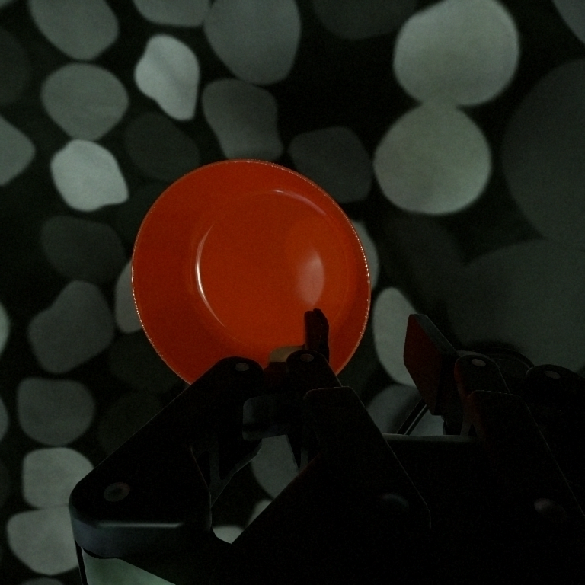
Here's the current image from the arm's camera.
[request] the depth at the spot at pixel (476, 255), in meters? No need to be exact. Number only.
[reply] 0.21
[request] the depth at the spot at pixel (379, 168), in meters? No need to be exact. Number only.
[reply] 0.22
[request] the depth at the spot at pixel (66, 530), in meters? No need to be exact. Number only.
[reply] 0.23
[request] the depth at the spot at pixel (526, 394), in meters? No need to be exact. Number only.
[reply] 0.12
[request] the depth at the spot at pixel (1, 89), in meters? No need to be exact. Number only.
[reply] 0.21
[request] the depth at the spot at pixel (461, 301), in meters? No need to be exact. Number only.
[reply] 0.22
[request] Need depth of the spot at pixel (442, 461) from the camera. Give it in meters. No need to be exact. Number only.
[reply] 0.09
